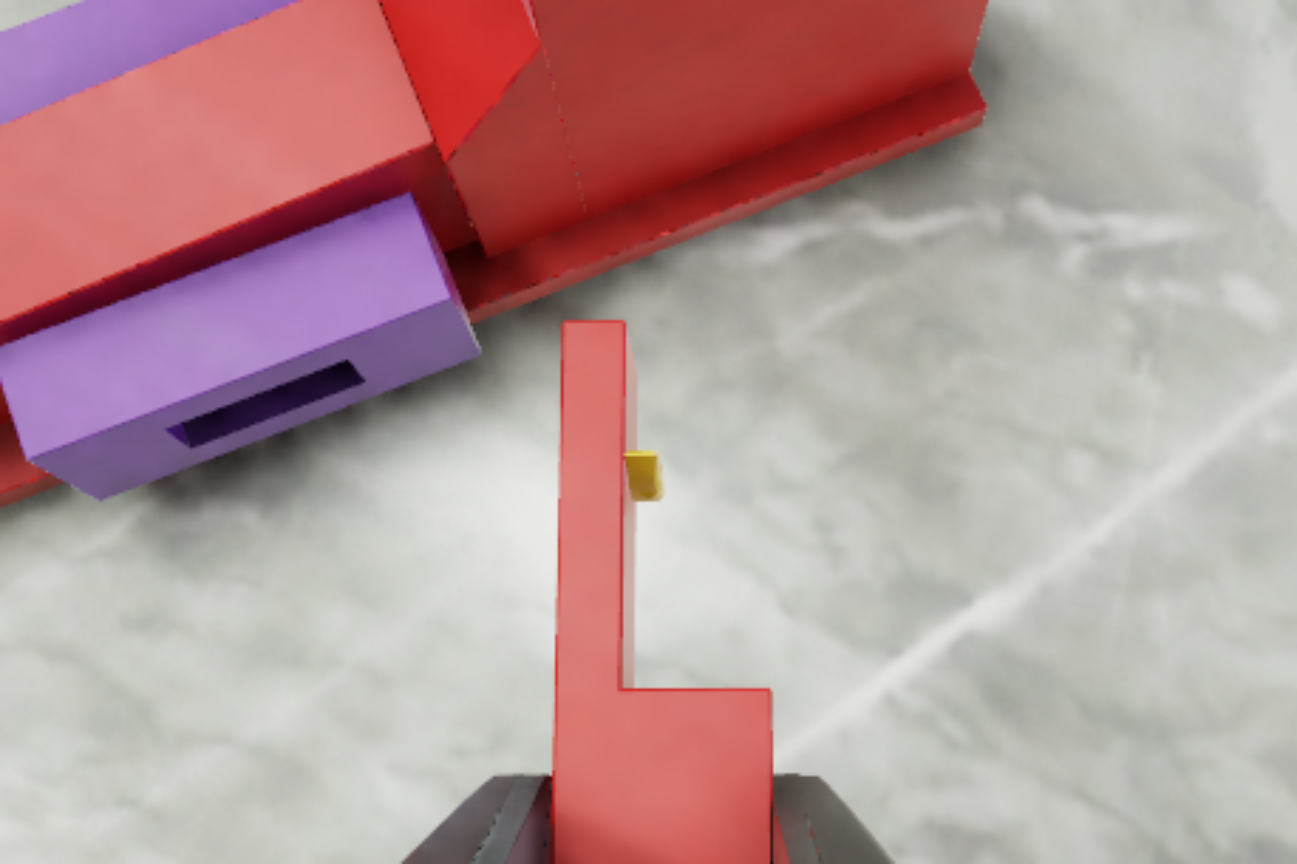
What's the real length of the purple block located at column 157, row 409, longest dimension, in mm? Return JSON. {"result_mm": 55}
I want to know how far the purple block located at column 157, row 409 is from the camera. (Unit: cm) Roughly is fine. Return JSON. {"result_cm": 20}
